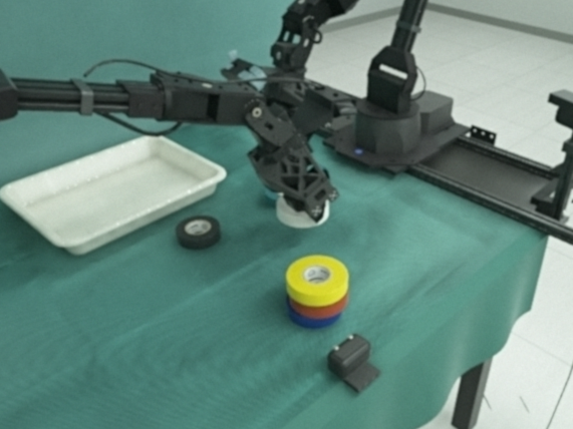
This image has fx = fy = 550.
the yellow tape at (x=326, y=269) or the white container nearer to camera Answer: the yellow tape
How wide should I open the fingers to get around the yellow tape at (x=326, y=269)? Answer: approx. 74 mm
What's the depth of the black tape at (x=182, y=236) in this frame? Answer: approx. 818 mm
